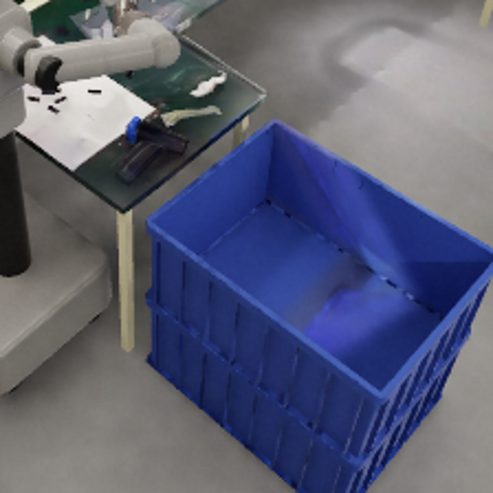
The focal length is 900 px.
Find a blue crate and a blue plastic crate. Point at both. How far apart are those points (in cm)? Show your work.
Blue crate: at (346, 304), depth ≈ 255.9 cm
Blue plastic crate: at (296, 467), depth ≈ 247.6 cm
Gap in the image plane ≈ 46.1 cm
Depth gap = 255.9 - 247.6 = 8.3 cm
Total distance = √(gap in the image plane² + depth gap²) = √(46.1² + 8.3²) = 46.8 cm
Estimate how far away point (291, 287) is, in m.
2.606
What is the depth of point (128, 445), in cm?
262.7
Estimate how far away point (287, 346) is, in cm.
218.2
